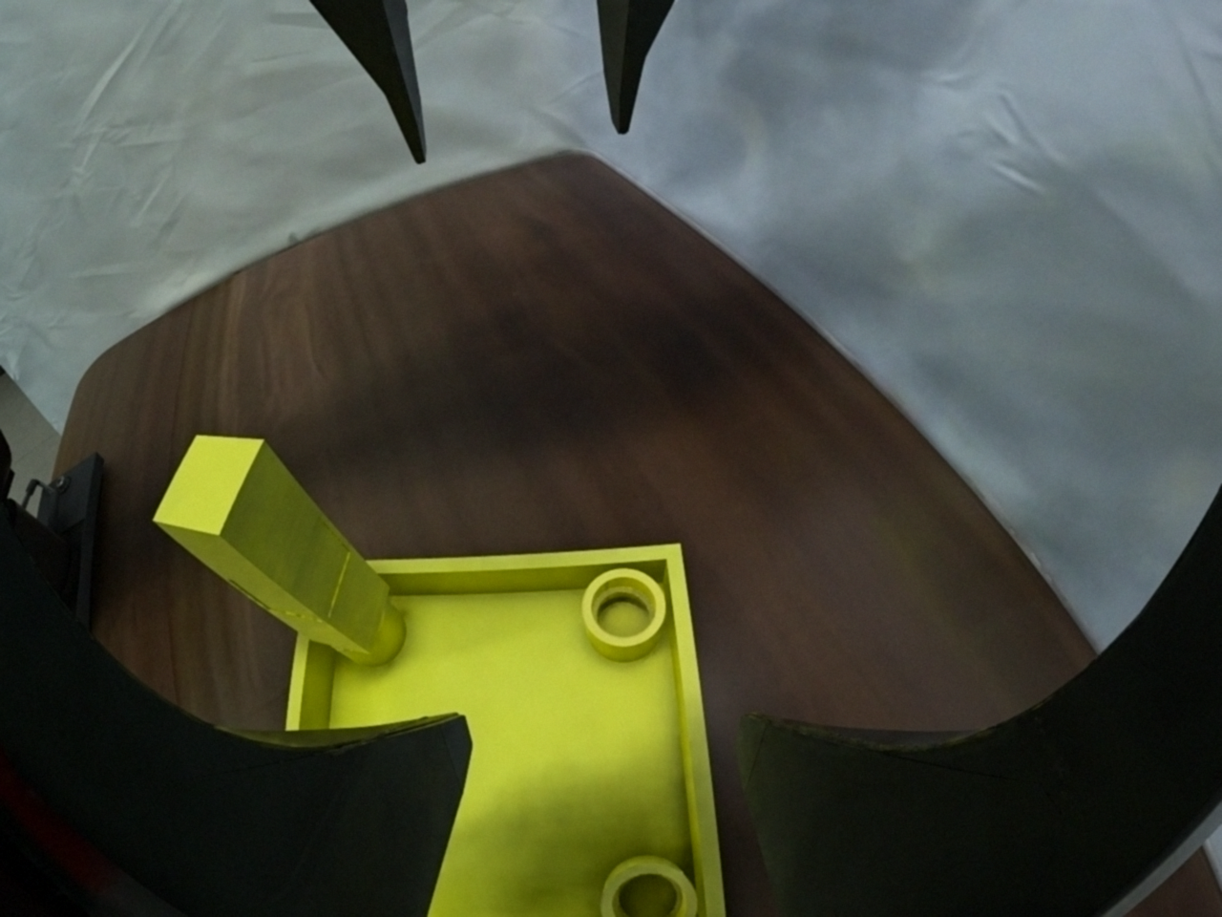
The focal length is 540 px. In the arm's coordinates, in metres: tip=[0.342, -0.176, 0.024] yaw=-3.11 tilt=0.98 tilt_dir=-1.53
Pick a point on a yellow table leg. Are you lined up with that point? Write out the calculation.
Yellow table leg: pixel (228, 527)
Going straight down, the gripper lands at: (611, 749)
Offset right in the image ≈ -0.094 m
Offset up in the image ≈ 0.032 m
Image right, in the arm's axes = (cos(yaw), sin(yaw)) = (cos(-3.11), sin(-3.11)) = (-1.000, -0.032)
Image up, in the arm's axes = (-sin(yaw), cos(yaw)) = (0.032, -1.000)
Move = offset right × image right + offset up × image up = -0.094 × (-1.000, -0.032) + 0.032 × (0.032, -1.000) = (0.095, -0.029) m
New position = tip + move = (0.342, -0.176) + (0.095, -0.029) = (0.437, -0.205) m
Distance to move = √(0.095² + (-0.029)²) = 0.099 m
Lined up (within 0.02 m)? 0.099 ≥ 0.02, so no
